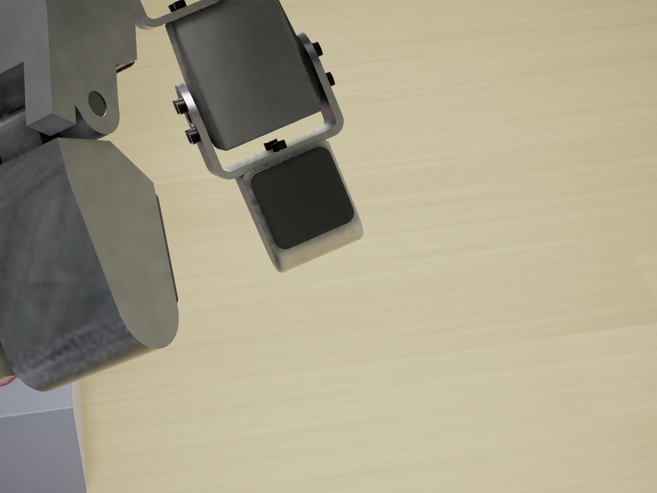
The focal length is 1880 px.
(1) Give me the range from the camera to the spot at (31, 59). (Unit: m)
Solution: That's 0.273 m.
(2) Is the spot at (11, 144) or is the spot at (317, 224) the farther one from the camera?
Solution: It's the spot at (317, 224).
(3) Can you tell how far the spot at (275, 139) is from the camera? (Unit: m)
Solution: 0.493 m or so.
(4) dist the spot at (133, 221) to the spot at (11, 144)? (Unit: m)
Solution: Roughly 0.022 m.
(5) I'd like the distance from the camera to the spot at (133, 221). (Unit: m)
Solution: The depth is 0.276 m.
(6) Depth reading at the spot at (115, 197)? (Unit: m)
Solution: Close to 0.274 m.
